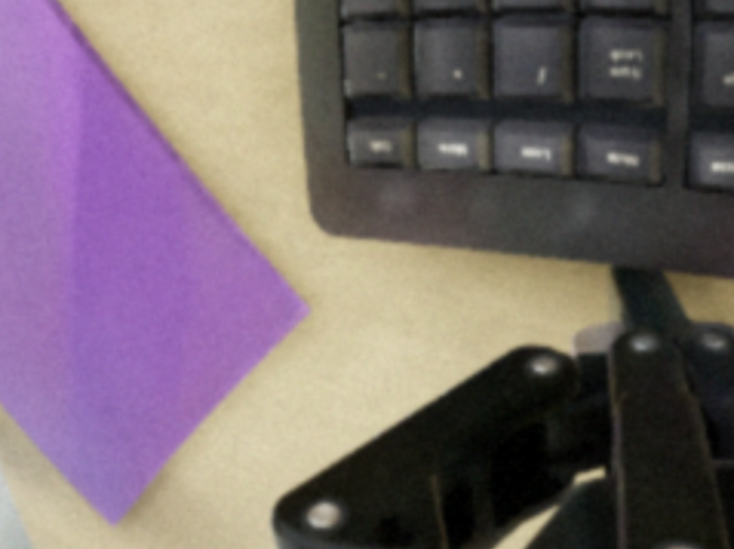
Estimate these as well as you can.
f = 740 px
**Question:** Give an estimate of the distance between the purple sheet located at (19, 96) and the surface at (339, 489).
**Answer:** I'd say 24.7 cm.

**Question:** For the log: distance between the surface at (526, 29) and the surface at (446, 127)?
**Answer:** Straight line: 2.9 cm.

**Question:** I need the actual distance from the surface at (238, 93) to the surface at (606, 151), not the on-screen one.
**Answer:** About 12.5 cm, straight-line.

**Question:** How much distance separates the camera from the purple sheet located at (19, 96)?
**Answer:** Roughly 27.3 cm from the viewpoint.

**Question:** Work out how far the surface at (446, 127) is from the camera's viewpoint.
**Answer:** 16.2 cm or so.

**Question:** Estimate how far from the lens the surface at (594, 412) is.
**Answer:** 11.6 cm from the camera.

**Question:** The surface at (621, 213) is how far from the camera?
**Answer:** About 15.0 cm from the camera.

